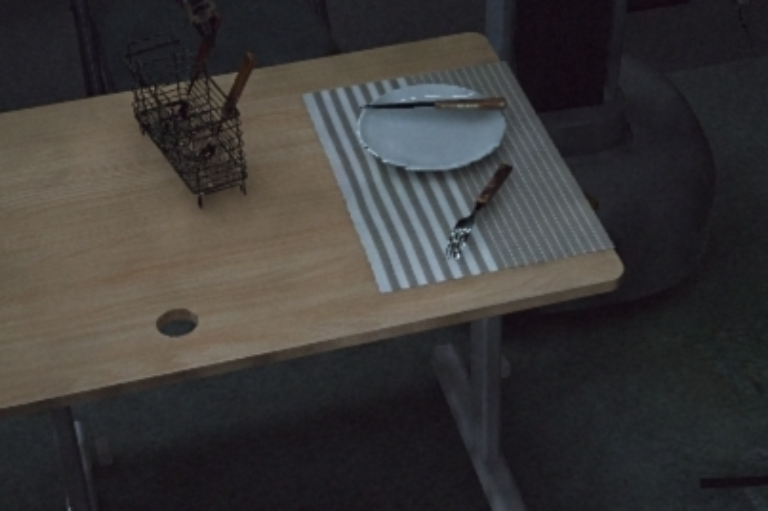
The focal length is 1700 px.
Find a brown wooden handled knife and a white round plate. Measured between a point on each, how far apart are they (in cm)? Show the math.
Brown wooden handled knife: pixel (494, 102), depth ≈ 234.4 cm
White round plate: pixel (404, 145), depth ≈ 230.8 cm
Gap across the image ≈ 13.7 cm
Depth gap = 234.4 - 230.8 = 3.6 cm
Straight-line distance = √(gap across the image² + depth gap²) = √(13.7² + 3.6²) = 14.2 cm
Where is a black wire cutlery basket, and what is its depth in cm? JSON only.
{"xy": [162, 145], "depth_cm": 228.0}
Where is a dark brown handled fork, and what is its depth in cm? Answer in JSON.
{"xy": [500, 172], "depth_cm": 224.4}
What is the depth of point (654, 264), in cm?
283.5
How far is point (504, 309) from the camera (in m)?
2.067
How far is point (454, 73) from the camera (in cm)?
245.4
